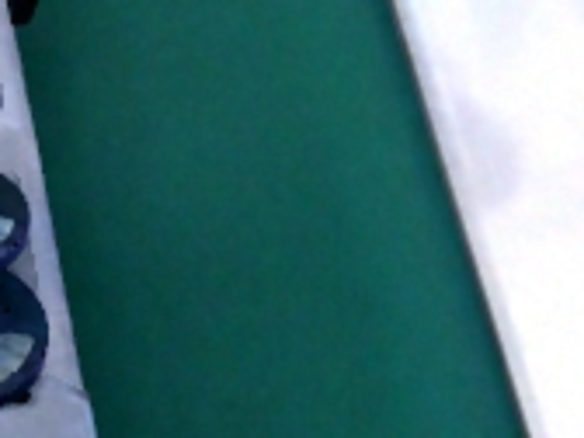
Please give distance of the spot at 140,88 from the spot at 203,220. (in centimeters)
3.7
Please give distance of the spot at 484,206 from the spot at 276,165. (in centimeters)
4.0
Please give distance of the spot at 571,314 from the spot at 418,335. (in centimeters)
2.8
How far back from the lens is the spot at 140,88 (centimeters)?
65.4
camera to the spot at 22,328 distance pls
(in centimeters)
58.6
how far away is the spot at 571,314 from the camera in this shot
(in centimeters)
61.8
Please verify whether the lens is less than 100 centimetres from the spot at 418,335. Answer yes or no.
Yes.
